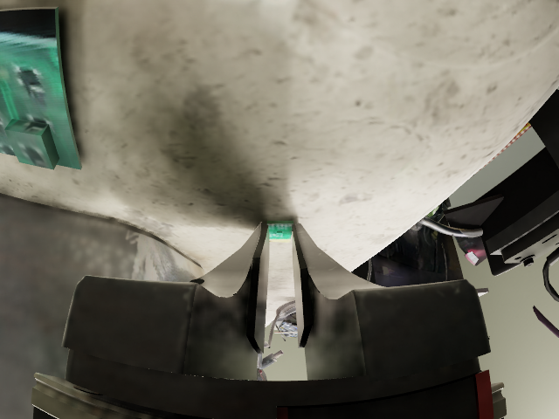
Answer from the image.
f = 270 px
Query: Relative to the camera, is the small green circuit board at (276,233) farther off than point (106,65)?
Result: yes
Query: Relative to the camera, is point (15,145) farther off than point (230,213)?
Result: no
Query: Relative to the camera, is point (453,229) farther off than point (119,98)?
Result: yes
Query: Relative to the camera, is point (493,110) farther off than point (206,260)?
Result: no
